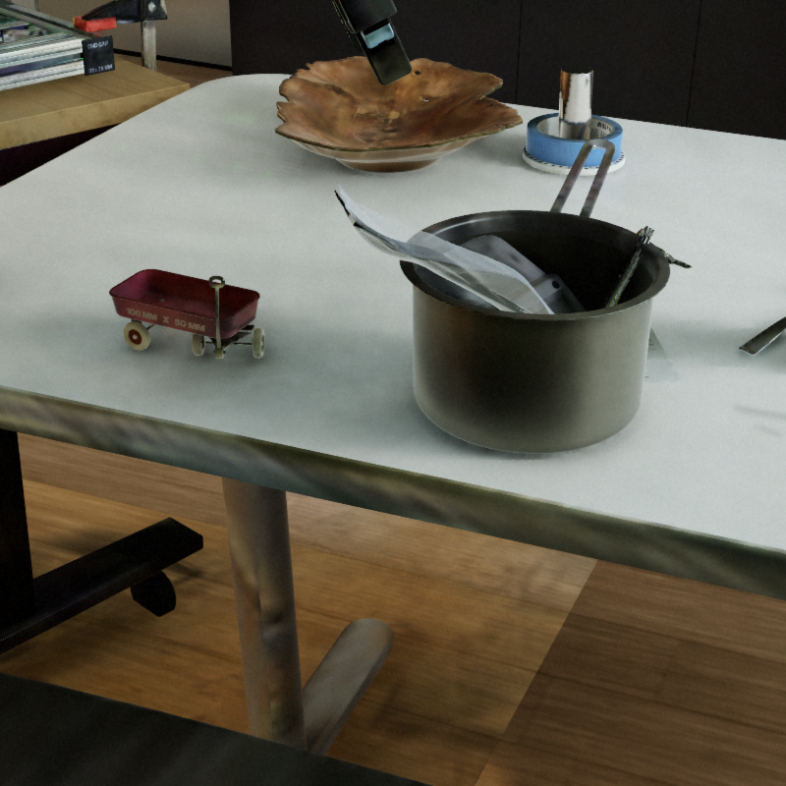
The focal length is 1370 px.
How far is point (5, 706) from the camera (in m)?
0.954
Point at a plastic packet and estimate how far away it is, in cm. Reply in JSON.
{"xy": [502, 278], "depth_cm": 84.2}
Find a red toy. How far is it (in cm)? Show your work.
Location: (176, 295)
Endpoints: (114, 305), (253, 321)
Size in pixels = sqrt((253 - 114)**2 + (321 - 305)**2) = 140 px
Actual size ~ 9.9 cm
Distance from the camera = focal length * actual size / size in pixels = 1370 * 9.9 / 140 = 96.9 cm
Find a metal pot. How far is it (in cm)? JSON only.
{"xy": [589, 355], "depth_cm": 83.6}
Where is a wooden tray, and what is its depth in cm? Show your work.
Location: (462, 115)
Endpoints: (277, 111), (522, 119)
Size in pixels = sqrt((522 - 277)**2 + (119 - 111)**2) = 245 px
Actual size ~ 24.0 cm
Distance from the camera = focal length * actual size / size in pixels = 1370 * 24.0 / 245 = 134.2 cm
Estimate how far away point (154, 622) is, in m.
1.840
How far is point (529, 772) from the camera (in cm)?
163.9
